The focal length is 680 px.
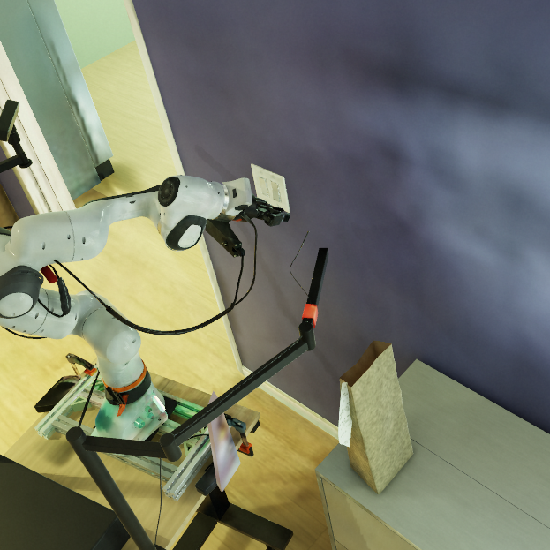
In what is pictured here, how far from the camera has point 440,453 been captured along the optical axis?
1.73m

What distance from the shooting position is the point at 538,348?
5.217 feet

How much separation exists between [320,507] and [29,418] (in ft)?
4.56

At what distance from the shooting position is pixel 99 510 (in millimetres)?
1635

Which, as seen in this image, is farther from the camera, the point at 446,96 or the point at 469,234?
the point at 469,234

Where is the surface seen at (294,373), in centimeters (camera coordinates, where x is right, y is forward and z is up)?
(7.6, 265.0, -38.6)

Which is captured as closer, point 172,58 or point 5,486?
point 5,486

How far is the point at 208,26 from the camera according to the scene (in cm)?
174.5

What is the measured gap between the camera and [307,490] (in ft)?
8.47

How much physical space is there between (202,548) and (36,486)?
3.136ft

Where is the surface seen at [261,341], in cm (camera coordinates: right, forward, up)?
(-5.2, 268.0, -26.1)

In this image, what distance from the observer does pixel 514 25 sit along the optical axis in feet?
3.80

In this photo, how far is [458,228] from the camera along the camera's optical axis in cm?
154.0

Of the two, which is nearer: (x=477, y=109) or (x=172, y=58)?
(x=477, y=109)

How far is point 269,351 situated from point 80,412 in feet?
2.86

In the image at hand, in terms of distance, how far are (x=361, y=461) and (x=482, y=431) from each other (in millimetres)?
355

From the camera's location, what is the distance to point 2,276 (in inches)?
54.30
